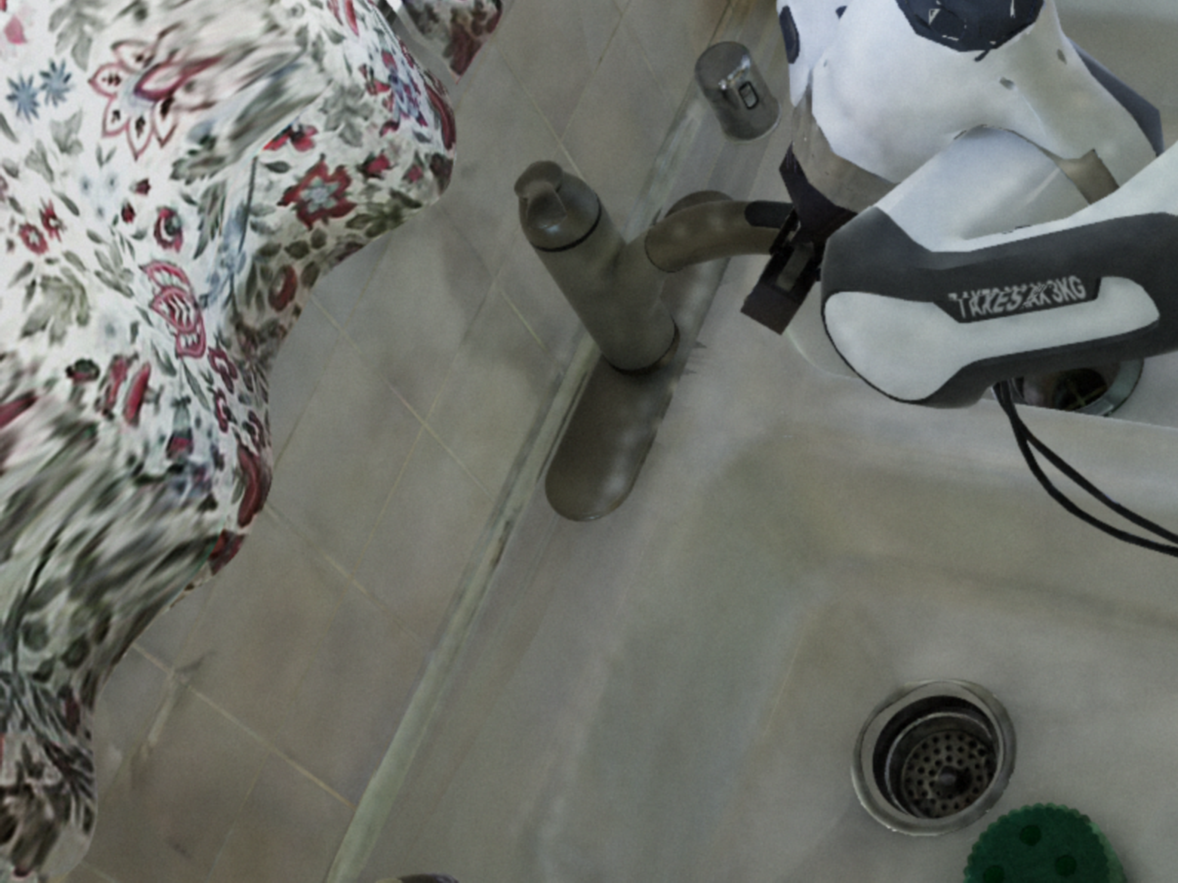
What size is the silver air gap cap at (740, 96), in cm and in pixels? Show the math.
Actual size ≈ 7.8 cm
Edge pixels: (714, 44), (762, 140)
Size in the image = √((762 - 714)² + (140 - 44)²) = 107 px
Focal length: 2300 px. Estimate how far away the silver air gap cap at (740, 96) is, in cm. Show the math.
Distance from the camera = focal length · actual size / size in the image = 2300 · 7.8 / 107 = 167.7 cm
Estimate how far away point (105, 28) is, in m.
1.096
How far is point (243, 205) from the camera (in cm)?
119.9
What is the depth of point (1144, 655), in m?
1.543
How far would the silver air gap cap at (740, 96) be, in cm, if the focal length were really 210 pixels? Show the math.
Distance from the camera = focal length · actual size / size in the image = 210 · 7.8 / 107 = 15.3 cm
